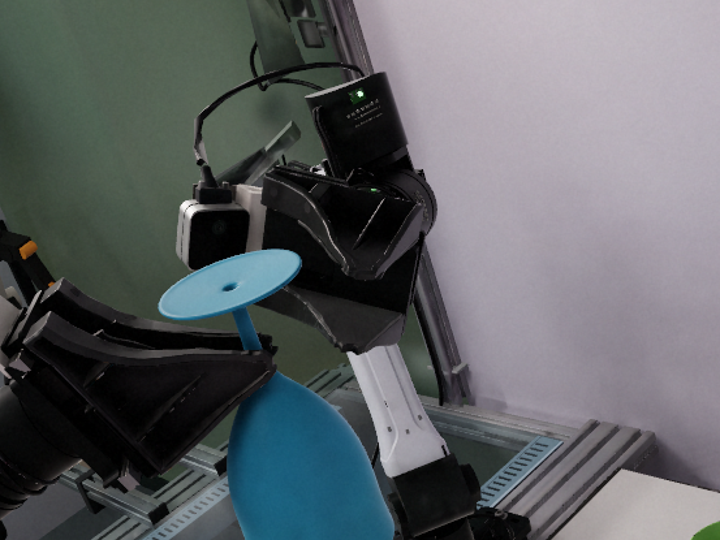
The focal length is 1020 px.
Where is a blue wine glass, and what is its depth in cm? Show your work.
Location: (306, 444)
Edge pixels: (233, 506), (366, 454)
Size in pixels = √((366 - 233)² + (506 - 454)²) = 143 px
True size ≈ 7.7 cm
Distance from the camera = focal length · true size / size in pixels = 1020 · 7.7 / 143 = 54.9 cm
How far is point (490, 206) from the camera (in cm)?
123.7
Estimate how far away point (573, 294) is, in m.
1.21
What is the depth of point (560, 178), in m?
1.14
